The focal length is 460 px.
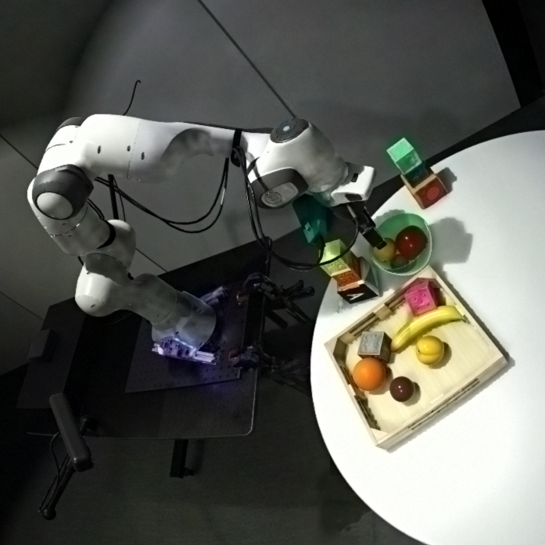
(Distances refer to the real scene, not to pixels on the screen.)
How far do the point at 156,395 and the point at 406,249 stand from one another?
32.12 inches

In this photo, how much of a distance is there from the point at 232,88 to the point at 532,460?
172.7 centimetres

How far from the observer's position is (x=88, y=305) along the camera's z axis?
3.207ft

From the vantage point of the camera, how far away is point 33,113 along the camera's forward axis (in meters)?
1.850

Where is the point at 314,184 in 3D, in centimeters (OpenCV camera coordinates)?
(7.6, -16.0, 81.2)

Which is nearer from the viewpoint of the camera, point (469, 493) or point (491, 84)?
point (469, 493)

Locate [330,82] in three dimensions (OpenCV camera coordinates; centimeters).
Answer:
(24.6, -80.9, 181.9)

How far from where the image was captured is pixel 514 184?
3.222 ft

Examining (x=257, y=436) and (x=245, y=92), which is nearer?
(x=245, y=92)

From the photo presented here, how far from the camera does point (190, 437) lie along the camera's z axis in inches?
44.75

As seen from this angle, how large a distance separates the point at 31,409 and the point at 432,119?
2.124 m

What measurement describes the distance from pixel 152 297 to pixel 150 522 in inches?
62.71

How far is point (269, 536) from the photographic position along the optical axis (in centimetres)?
168.5

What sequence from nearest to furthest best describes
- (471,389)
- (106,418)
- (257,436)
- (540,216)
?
1. (471,389)
2. (540,216)
3. (106,418)
4. (257,436)

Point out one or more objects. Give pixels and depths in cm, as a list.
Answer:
- yellow banana (452, 313): 90.7 cm

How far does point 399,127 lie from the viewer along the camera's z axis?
6.599 ft

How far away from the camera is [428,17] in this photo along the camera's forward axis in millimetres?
1579

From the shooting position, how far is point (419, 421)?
2.743ft
